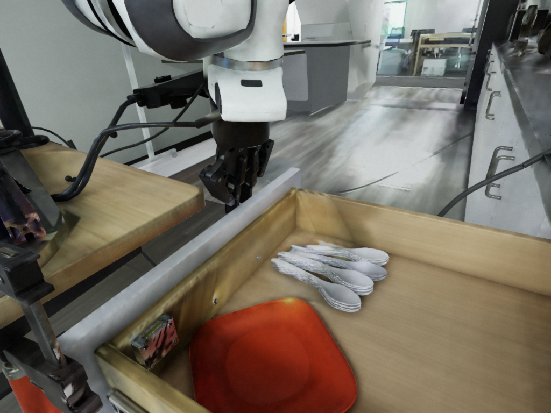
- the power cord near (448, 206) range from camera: 53.0 centimeters
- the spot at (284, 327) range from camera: 38.2 centimeters
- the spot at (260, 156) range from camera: 47.7 centimeters
